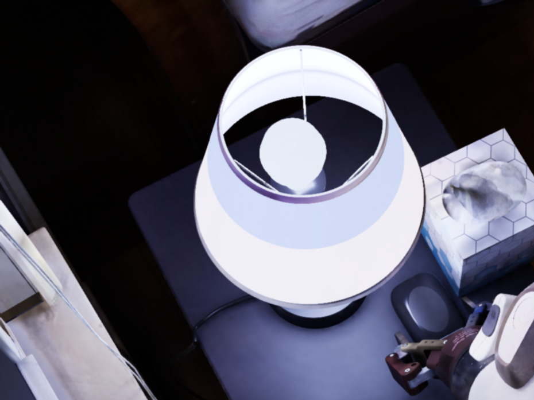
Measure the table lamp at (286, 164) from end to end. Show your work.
Real size ≈ 22.6 cm
Edge pixels: (221, 99), (395, 273)
Size in pixels = √((395 − 221)² + (273 − 99)²) = 246 px
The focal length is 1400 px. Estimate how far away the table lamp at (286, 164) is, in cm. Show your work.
Depth = focal length × real size / size in pixels = 1400 × 22.6 / 246 = 128.6 cm
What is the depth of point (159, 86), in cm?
239.7
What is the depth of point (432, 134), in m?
1.626
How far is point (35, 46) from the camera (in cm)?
242.9
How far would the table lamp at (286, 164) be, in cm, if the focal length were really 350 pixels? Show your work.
Depth = focal length × real size / size in pixels = 350 × 22.6 / 246 = 32.2 cm
